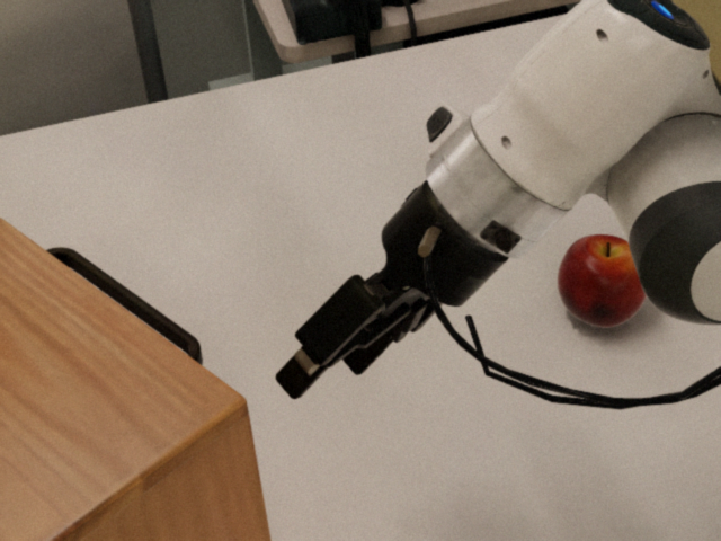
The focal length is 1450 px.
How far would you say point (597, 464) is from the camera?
1.215m

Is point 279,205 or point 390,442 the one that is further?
point 279,205

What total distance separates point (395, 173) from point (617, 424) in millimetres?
410

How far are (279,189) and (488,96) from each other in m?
0.274

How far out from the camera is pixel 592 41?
85.4 centimetres

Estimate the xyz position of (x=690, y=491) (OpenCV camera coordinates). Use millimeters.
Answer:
(271, 182, 1188)

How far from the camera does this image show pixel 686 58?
0.853 metres

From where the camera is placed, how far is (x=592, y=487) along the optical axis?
3.928ft

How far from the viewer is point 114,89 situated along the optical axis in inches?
79.67

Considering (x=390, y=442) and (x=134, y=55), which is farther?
(x=134, y=55)

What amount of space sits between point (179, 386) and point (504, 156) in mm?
240

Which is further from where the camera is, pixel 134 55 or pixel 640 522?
pixel 134 55

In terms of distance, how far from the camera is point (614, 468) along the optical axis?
1.211 m

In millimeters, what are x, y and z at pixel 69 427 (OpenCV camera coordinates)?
(-167, 90, 831)

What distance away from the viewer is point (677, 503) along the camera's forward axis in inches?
46.46

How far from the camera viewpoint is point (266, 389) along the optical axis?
130.3 centimetres

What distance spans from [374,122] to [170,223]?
0.869 feet

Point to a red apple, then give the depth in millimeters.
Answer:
(599,262), 1290 millimeters
